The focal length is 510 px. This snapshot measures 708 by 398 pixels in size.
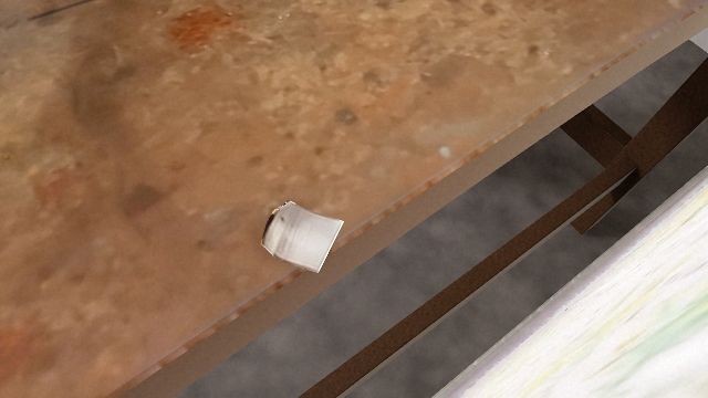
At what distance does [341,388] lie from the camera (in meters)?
0.676

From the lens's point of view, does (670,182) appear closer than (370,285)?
No

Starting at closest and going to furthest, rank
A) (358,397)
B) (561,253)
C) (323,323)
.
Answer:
(358,397) → (323,323) → (561,253)

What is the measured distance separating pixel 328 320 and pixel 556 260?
0.508m

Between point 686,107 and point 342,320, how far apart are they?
2.250ft

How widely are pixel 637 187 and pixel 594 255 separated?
242 mm

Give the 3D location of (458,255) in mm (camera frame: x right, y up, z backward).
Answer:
(220, -120, -1076)

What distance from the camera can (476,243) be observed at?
1096 millimetres

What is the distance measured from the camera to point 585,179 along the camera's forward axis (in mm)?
1215

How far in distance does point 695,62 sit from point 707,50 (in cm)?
7.2

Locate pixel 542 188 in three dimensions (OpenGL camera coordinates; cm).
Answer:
(43.8, 2.4, -118.9)

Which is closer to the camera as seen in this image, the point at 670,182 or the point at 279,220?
the point at 279,220

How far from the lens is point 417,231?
1096 mm

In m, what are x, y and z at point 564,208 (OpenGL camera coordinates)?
(0.355, -0.016, -0.861)

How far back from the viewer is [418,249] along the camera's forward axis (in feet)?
3.526

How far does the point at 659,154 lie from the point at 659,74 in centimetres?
69.7

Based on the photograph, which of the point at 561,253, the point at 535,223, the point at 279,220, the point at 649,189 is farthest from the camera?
the point at 649,189

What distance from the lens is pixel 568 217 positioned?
2.798 feet

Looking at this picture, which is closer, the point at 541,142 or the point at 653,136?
the point at 653,136

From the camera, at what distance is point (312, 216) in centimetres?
20.3

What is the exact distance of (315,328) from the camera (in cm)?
96.6

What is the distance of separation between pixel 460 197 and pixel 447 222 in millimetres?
77

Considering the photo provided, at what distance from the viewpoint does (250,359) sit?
3.035 ft
